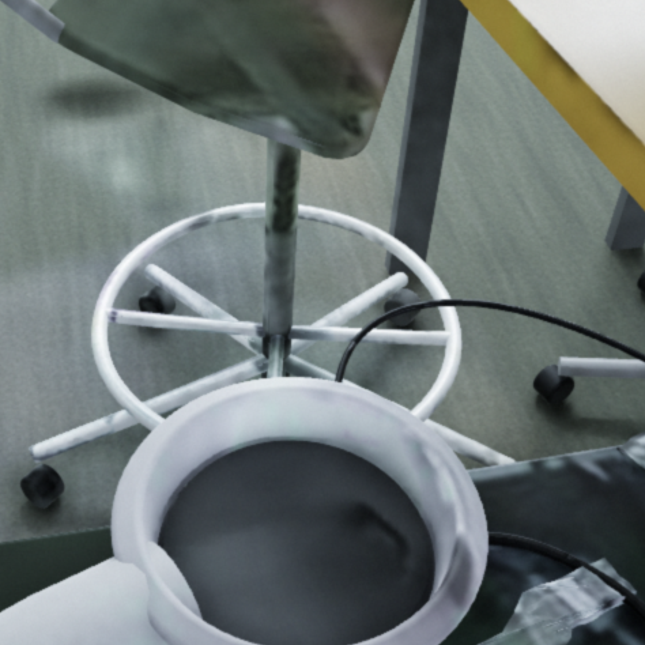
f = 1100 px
Is point x=210, y=641 more than 44 centimetres from where the picture was taken? Yes or no? -> No.
Is the white handheld gadget at x=297, y=504 more than 20 centimetres from where the picture was taken? Yes or no? -> Yes.
Is point x=169, y=91 more than 200 centimetres from where the picture was taken? Yes or no? -> No.
Is point x=229, y=86 more than 200 centimetres from where the picture was taken? Yes or no? -> No.
